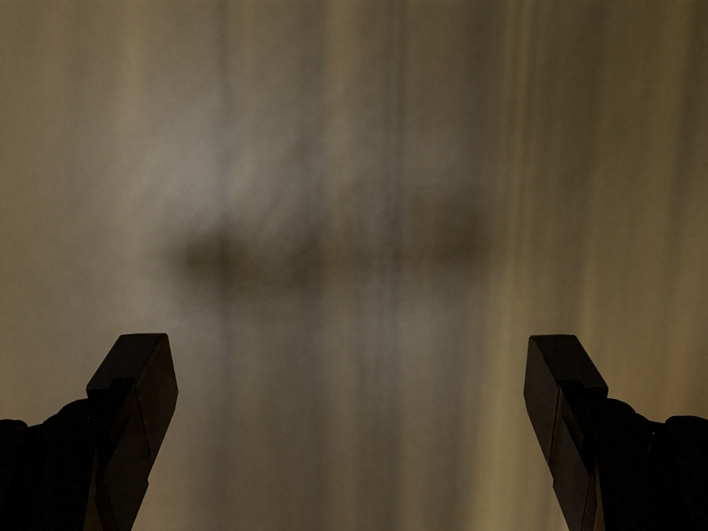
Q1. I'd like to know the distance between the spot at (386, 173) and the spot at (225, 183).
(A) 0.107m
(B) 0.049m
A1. B

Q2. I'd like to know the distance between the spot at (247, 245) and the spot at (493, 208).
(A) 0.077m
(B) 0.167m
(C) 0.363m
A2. A

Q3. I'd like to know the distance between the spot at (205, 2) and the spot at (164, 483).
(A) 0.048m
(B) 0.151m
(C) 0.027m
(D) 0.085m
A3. B

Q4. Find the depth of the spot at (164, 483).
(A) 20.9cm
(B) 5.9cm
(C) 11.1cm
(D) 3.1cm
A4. A

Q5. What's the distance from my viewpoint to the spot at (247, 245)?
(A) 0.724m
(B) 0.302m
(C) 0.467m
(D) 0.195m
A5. D

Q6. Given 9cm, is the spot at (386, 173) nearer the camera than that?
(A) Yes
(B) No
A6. B

